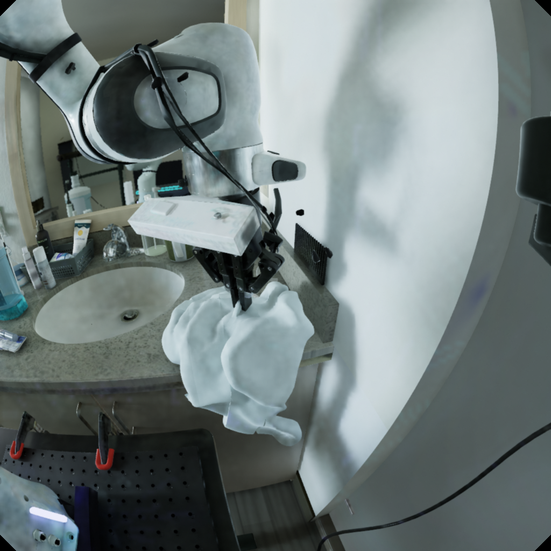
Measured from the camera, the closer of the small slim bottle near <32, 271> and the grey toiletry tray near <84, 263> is the small slim bottle.
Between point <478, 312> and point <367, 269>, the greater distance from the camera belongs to point <367, 269>.
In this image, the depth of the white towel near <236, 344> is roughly 28.2 centimeters.
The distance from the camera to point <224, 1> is 46.8 centimeters.
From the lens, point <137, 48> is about 11.2 centimeters away.
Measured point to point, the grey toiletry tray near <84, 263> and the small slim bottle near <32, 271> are 17.7 centimeters apart.
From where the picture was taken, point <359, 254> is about 30.7 centimeters away.
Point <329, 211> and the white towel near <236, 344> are 22.8 centimeters apart.
